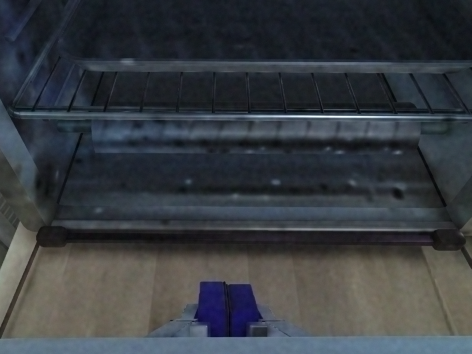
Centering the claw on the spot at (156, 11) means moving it 4.7 cm to the left and 17.6 cm up.
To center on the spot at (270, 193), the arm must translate right.
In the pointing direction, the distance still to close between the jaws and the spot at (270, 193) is 10.5 cm.
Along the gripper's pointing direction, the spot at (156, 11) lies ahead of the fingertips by 9.9 cm.
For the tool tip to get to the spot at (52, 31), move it 11.5 cm to the left, 15.5 cm up and 8.4 cm forward.
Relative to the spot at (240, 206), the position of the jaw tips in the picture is lower.
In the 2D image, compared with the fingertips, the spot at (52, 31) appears higher.
